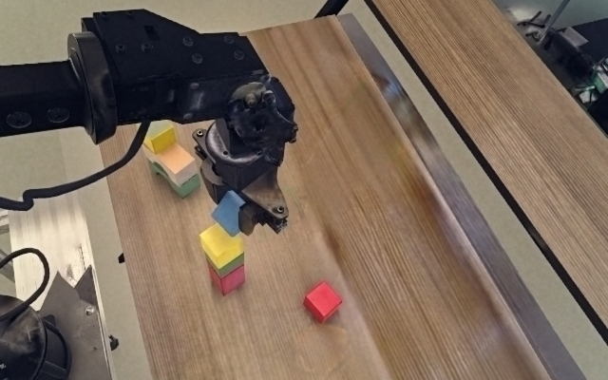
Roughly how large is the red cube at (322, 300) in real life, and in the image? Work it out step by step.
Actual size ≈ 3.7 cm
Opposite edges: (310, 312), (334, 290)
Size in the image = √((334 - 310)² + (312 - 290)²) = 33 px
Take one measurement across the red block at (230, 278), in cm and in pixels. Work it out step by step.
Actual size ≈ 3.9 cm
Opposite edges: (211, 276), (244, 281)
Size in the image = √((244 - 211)² + (281 - 276)²) = 33 px
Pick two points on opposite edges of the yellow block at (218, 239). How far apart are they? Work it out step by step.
Actual size ≈ 3.9 cm
Opposite edges: (210, 227), (233, 259)
Size in the image = √((233 - 210)² + (259 - 227)²) = 39 px
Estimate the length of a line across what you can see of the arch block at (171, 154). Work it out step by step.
Actual size ≈ 3.2 cm
Opposite edges: (161, 166), (180, 146)
Size in the image = √((180 - 161)² + (166 - 146)²) = 28 px
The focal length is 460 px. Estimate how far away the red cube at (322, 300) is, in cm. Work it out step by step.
Distance = focal length · actual size / size in the image = 460 · 3.7 / 33 = 51.6 cm
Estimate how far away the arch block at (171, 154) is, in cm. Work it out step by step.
Distance = focal length · actual size / size in the image = 460 · 3.2 / 28 = 52.6 cm
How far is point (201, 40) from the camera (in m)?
0.23
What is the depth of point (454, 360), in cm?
50.6
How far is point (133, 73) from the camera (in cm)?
20.6
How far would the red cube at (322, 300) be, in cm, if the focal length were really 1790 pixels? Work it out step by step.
Distance = focal length · actual size / size in the image = 1790 · 3.7 / 33 = 200.7 cm
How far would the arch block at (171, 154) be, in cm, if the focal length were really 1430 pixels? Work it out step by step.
Distance = focal length · actual size / size in the image = 1430 · 3.2 / 28 = 163.4 cm
